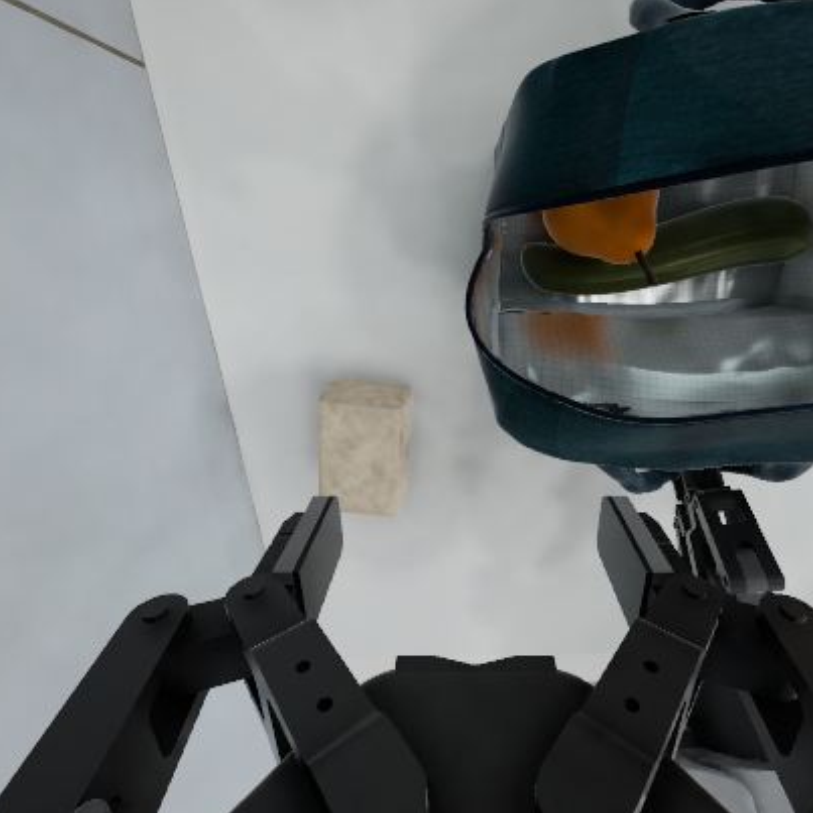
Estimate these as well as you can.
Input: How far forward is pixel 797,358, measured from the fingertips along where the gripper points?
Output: roughly 11.2 centimetres
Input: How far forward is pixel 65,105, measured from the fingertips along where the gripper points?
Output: roughly 15.4 centimetres
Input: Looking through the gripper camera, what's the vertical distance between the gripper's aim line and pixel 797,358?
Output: up 2.2 centimetres
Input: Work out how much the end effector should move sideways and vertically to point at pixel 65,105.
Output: left 21.0 centimetres and up 14.6 centimetres
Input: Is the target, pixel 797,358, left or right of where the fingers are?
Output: right
